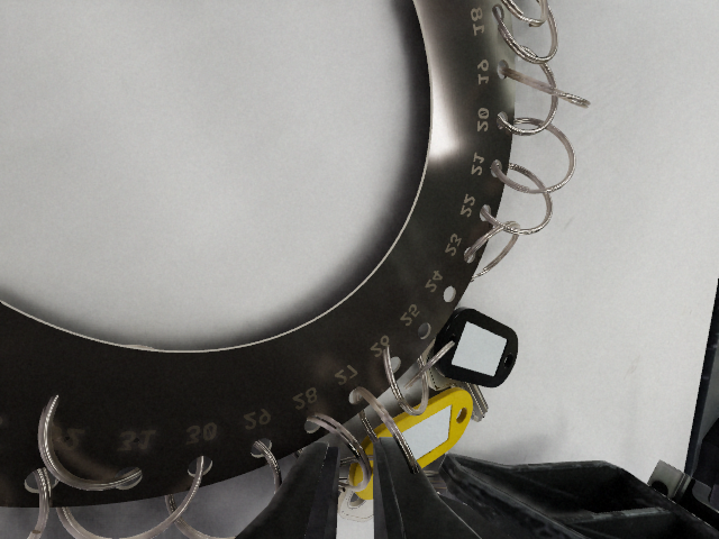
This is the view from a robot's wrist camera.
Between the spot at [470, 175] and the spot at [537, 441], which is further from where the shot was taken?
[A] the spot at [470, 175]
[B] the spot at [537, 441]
[B]
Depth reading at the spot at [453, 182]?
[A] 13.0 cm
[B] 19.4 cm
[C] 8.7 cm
[C]
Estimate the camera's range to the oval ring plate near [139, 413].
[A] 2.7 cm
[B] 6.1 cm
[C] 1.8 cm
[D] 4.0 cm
[B]
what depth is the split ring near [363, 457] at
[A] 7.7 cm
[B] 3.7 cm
[A]
